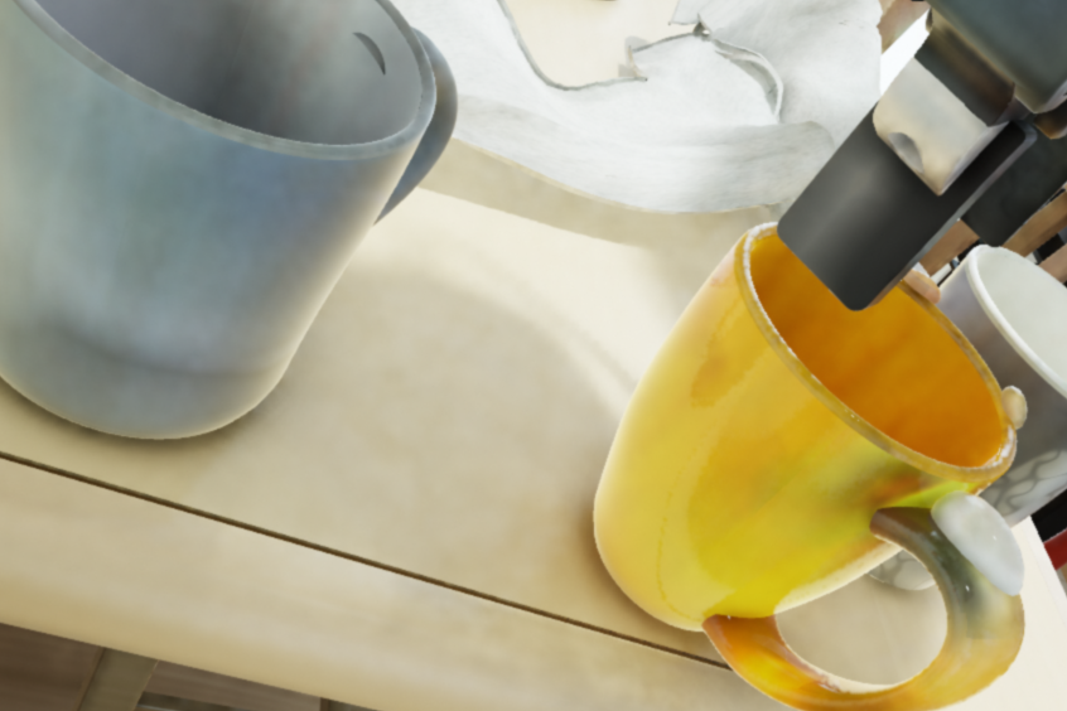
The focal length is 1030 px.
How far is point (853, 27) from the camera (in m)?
0.526
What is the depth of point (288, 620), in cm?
23.5
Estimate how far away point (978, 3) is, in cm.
12.6
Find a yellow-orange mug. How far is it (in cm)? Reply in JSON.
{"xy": [739, 415], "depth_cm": 23.3}
